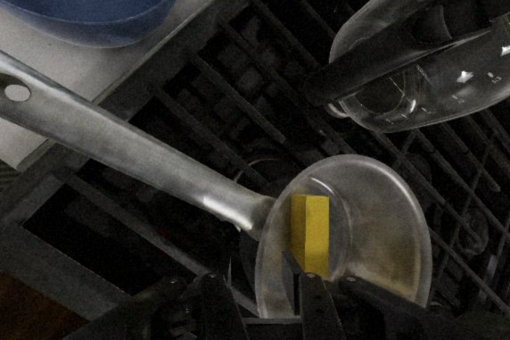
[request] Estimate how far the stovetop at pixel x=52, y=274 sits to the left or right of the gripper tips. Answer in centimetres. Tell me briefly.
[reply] My estimate is 15.6 centimeters to the left.
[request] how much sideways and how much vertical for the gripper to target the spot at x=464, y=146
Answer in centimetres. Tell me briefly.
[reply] Translate 33.8 centimeters to the right and 11.4 centimeters up.
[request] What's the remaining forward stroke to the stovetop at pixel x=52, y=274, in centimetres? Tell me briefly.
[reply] 1.1 centimeters or so.
